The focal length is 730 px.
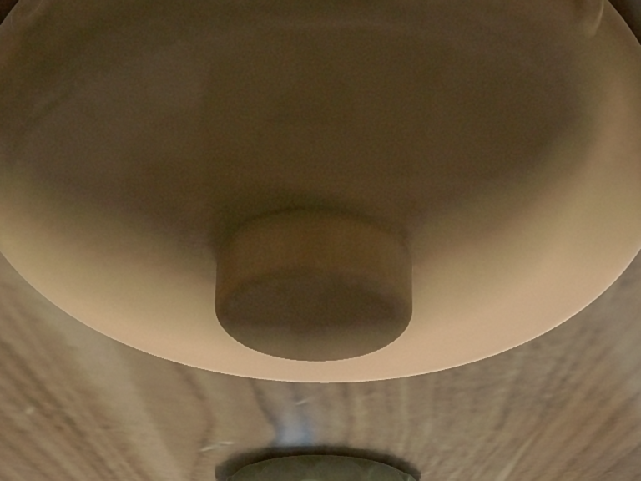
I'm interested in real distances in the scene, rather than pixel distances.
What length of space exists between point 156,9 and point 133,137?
1.7 cm

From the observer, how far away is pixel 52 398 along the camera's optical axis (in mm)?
189

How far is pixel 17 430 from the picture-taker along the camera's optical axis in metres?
0.209

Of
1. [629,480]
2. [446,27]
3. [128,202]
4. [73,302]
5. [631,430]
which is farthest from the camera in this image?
[629,480]

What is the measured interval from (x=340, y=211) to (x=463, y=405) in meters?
0.114

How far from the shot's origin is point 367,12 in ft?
0.219

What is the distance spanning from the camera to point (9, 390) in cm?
18.5

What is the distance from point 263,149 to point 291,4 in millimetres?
19

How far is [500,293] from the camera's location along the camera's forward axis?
0.349 ft

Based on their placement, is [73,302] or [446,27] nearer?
[446,27]

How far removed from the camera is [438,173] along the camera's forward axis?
0.276 feet

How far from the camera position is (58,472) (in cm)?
24.1

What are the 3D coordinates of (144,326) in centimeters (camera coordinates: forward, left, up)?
(11.7, 2.8, -1.4)

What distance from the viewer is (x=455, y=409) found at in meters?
0.191

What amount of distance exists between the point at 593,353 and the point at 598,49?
105 millimetres

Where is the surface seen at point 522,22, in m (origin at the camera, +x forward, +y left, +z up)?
(0.069, -0.019, 0.021)

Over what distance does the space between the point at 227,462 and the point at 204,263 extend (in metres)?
0.146

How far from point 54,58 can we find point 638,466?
0.216 metres

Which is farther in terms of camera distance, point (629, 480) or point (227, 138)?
point (629, 480)

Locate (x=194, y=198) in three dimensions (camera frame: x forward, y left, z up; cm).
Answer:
(8.9, 1.5, 0.5)

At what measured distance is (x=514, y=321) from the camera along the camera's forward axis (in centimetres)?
11.4

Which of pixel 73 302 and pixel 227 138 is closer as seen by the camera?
pixel 227 138

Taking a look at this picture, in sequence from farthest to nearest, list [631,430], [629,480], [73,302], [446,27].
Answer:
[629,480], [631,430], [73,302], [446,27]
